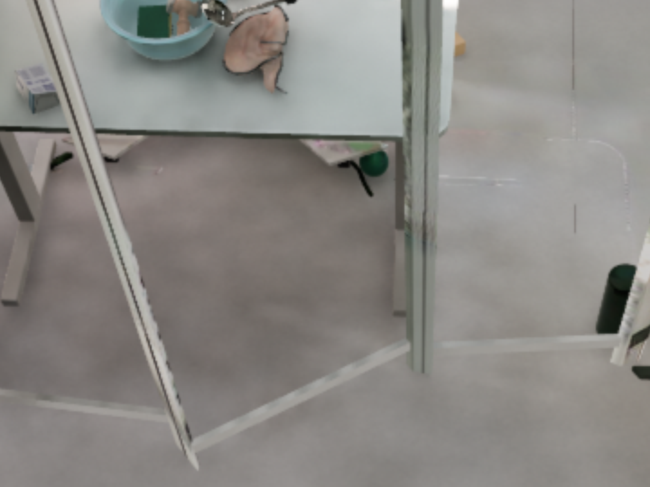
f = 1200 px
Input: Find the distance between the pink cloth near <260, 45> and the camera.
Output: 2.47 metres
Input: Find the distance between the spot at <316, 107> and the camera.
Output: 2.41 metres
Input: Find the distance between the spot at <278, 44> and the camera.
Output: 2.47 metres
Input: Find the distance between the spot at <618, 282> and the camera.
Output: 2.71 metres
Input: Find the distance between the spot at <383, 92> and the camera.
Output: 2.42 metres
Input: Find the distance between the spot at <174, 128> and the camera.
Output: 2.39 metres
